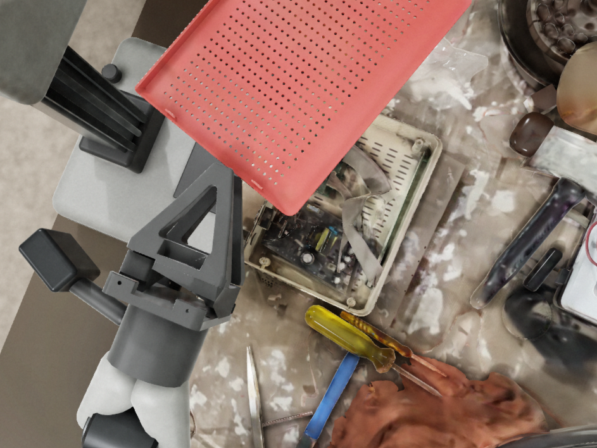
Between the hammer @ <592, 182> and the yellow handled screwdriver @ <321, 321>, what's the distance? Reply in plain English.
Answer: Straight-line distance, the hammer @ <592, 182> to the yellow handled screwdriver @ <321, 321>: 30.5 cm.
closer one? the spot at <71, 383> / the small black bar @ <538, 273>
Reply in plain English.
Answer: Out of the spot at <71, 383> and the small black bar @ <538, 273>, closest to the camera is the small black bar @ <538, 273>.
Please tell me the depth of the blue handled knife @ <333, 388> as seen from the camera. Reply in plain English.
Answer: From where the picture was taken, the blue handled knife @ <333, 388> is about 58.6 cm away.
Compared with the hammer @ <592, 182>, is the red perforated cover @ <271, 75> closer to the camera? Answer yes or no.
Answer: yes
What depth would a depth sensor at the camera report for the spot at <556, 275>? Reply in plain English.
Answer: From the lens, the spot at <556, 275> is about 59.1 cm away.
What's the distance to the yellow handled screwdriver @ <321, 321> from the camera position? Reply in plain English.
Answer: The yellow handled screwdriver @ <321, 321> lies at roughly 57.9 cm from the camera.
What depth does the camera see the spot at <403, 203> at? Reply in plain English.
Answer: From the lens, the spot at <403, 203> is about 57.5 cm away.
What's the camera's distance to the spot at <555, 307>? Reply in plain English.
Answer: The spot at <555, 307> appears at a camera distance of 58.7 cm.
